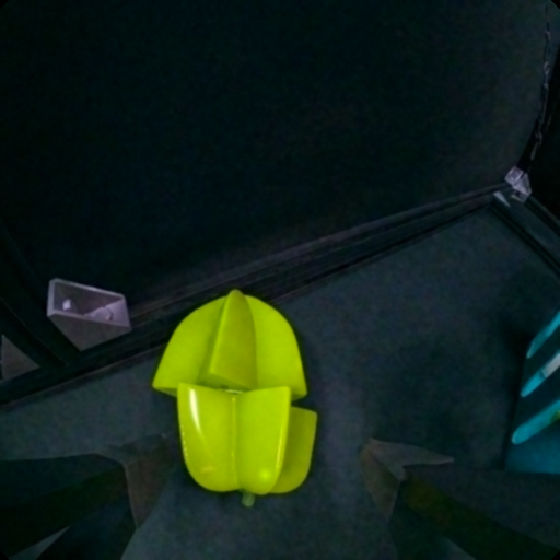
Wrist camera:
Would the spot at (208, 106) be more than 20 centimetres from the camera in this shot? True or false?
False.
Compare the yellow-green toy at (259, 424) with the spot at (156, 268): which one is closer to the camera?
The yellow-green toy at (259, 424).
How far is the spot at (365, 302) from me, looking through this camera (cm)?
15.3 centimetres.
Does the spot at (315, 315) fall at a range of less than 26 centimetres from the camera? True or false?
True.
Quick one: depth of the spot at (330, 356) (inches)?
5.1 inches.
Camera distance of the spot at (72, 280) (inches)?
3.6 inches.
